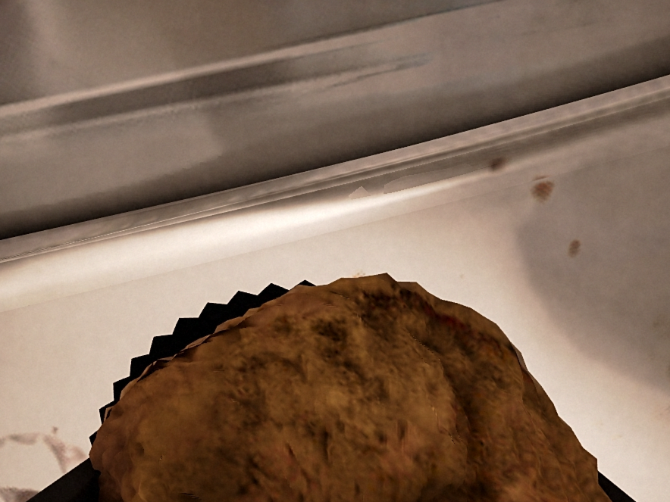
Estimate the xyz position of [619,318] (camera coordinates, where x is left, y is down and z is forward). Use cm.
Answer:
(-8.6, 2.0, 20.6)

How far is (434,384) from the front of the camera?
0.09 m

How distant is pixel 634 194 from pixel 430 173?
0.203 ft

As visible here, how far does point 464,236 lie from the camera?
204mm

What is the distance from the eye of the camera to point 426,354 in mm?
87

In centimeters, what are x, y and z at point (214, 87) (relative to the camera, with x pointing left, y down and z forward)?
(3.6, -4.9, 20.3)

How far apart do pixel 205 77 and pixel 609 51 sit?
12.0 cm

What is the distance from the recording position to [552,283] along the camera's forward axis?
0.20m

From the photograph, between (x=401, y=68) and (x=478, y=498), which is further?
(x=401, y=68)

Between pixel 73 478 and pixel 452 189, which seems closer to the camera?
pixel 73 478

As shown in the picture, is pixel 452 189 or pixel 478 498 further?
pixel 452 189

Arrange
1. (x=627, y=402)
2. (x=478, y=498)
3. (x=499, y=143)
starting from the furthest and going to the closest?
(x=627, y=402) > (x=499, y=143) > (x=478, y=498)

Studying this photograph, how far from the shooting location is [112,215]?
20.3 centimetres

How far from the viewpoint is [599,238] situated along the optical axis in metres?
0.20

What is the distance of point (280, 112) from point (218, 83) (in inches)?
0.80

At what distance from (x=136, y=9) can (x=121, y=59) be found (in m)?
0.01

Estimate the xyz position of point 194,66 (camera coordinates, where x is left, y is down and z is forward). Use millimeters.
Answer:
(42, -55, 202)

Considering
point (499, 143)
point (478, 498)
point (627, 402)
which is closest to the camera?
point (478, 498)

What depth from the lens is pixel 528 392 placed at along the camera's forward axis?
0.09 metres

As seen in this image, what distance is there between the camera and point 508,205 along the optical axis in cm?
20.2

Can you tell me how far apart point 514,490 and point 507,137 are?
123 mm

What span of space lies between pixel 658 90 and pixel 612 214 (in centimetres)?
3.8

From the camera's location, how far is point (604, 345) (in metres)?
0.21
